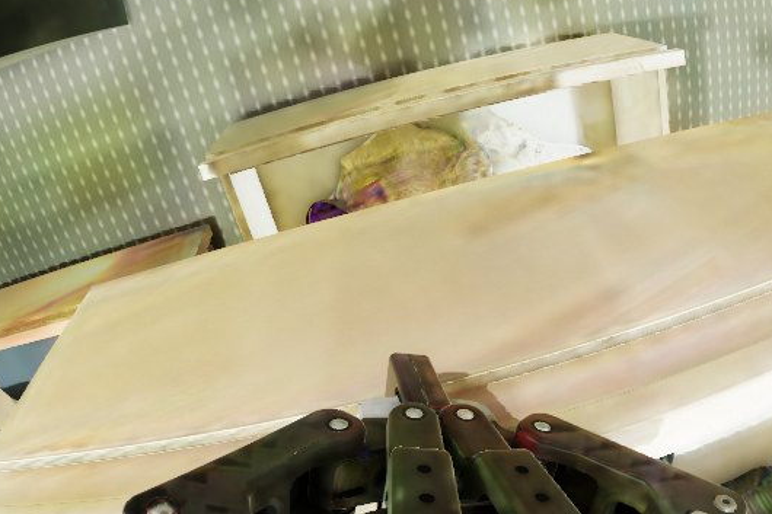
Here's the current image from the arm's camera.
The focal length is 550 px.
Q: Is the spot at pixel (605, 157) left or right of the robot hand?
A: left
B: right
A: B: right
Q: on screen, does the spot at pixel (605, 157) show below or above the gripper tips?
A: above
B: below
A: A: above
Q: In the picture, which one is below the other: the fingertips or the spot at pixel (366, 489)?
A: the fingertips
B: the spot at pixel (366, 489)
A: B: the spot at pixel (366, 489)
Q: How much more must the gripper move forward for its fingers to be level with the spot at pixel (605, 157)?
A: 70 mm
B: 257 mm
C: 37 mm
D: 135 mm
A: D: 135 mm
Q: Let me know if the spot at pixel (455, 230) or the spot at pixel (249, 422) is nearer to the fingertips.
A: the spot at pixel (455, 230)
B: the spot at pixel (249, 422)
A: B: the spot at pixel (249, 422)
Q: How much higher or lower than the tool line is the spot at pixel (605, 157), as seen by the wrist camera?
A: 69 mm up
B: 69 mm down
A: A: 69 mm up
